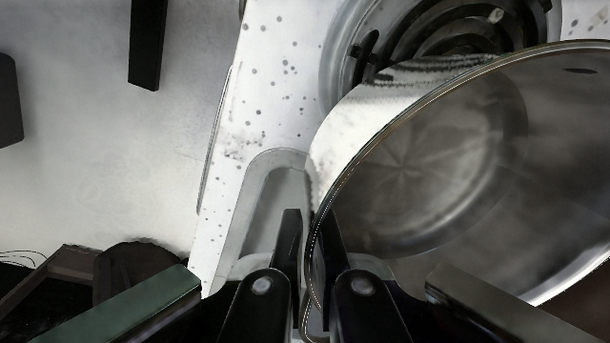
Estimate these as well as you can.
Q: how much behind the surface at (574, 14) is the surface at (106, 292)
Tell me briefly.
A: Approximately 60.0 centimetres.
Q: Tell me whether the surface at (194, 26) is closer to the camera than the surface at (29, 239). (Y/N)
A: Y
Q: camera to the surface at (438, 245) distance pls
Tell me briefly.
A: Close to 15.0 centimetres.
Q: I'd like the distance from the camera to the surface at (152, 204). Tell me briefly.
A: 86.5 centimetres.
